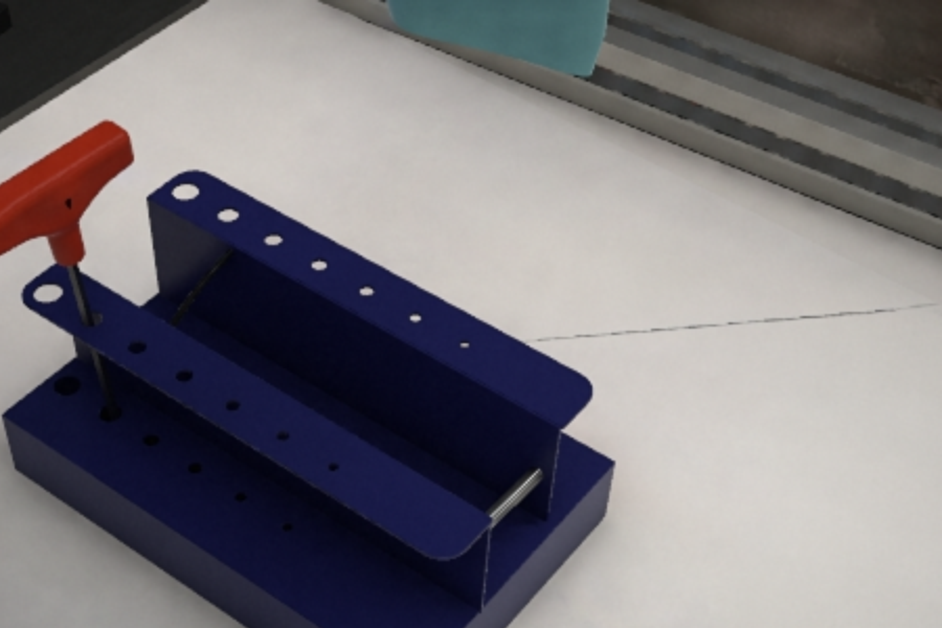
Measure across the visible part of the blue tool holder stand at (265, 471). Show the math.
Actual size ≈ 13.3 cm
Edge pixels: (186, 588), (400, 276)
Size in pixels = √((400 − 186)² + (588 − 276)²) = 378 px
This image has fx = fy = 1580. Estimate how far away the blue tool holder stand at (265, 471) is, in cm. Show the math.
Distance from the camera = focal length × actual size / size in pixels = 1580 × 13.3 / 378 = 55.6 cm
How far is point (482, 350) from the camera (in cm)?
53.3
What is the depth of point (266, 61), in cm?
77.7
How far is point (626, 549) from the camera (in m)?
0.58
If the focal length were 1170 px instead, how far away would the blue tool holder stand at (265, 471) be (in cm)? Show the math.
Distance from the camera = focal length × actual size / size in pixels = 1170 × 13.3 / 378 = 41.2 cm
